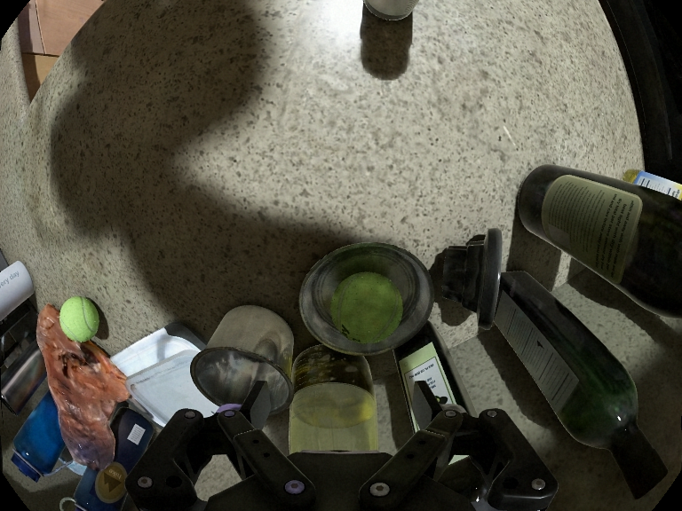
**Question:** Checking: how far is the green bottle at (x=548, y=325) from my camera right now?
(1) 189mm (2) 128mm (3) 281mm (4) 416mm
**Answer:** 1

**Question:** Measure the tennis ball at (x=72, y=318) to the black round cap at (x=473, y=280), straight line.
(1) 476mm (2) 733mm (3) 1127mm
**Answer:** 1

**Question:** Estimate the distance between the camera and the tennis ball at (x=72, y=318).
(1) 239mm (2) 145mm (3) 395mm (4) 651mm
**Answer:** 1

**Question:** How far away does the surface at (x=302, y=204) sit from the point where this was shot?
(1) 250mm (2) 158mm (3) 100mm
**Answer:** 1

